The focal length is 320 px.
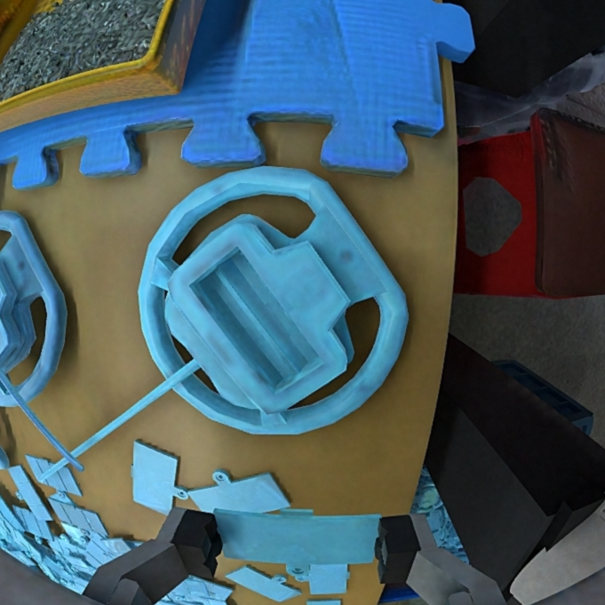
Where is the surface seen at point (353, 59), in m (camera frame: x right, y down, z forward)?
(0.019, -0.097, 0.100)

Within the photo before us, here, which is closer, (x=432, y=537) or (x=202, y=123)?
(x=432, y=537)

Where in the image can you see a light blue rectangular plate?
[26,486]

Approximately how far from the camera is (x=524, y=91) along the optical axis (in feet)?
1.121

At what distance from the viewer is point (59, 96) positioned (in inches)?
3.26

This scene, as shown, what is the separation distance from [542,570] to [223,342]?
0.300m

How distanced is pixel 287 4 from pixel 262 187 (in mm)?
89

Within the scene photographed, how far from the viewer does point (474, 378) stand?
436 millimetres

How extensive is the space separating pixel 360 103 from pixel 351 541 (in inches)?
6.06

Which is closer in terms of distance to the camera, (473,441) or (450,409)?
(473,441)

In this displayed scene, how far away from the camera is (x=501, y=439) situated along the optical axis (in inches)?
10.66

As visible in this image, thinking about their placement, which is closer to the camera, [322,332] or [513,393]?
[322,332]

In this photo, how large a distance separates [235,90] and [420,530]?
16.5 cm

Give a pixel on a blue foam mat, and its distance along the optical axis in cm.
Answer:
(353, 25), 9.7 cm

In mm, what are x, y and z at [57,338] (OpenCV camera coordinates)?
(-121, 18, 125)

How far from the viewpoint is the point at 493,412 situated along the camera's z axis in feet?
1.075

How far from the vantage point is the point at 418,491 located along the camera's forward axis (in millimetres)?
683

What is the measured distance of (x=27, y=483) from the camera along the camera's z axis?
15.9 centimetres

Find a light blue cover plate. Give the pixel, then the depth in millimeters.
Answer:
(338,542), 82 millimeters

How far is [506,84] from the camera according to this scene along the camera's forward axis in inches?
13.49
